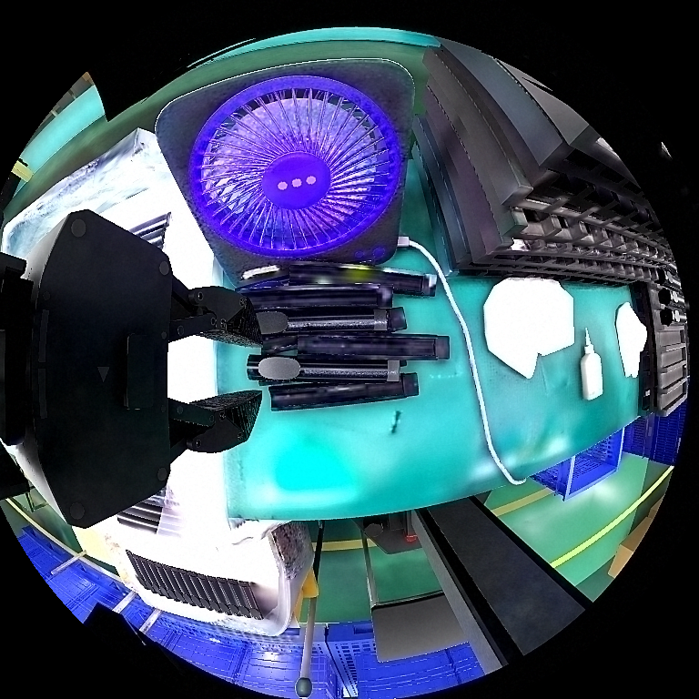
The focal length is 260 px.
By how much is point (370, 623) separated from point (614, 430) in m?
1.51

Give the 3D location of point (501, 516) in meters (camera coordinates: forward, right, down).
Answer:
(0.946, 0.731, 0.806)

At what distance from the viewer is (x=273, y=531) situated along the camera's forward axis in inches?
12.60

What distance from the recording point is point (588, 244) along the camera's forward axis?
0.439 feet

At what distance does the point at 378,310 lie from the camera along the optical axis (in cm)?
22.2

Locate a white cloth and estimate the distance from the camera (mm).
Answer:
(510, 320), 227 mm

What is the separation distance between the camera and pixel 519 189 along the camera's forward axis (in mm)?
97

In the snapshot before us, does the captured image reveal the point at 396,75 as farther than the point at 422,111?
No

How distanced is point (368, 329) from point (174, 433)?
6.49 inches

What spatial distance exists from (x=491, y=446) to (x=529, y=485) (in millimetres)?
1184

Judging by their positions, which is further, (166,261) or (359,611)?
(359,611)

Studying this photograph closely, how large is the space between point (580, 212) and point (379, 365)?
0.20 m

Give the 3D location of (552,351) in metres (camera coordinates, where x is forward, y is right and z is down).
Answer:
(0.236, 0.230, 0.003)

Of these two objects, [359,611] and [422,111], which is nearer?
[422,111]

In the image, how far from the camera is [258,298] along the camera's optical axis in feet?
0.71

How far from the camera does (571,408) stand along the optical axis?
237 mm

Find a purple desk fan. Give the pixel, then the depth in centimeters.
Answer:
[302, 176], 14.0 centimeters

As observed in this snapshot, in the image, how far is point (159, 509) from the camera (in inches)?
8.12

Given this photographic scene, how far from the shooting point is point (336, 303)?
8.64 inches

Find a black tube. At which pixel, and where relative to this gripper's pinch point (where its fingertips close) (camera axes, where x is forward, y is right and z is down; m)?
(261, 365), offset (0.012, -0.001, -0.002)
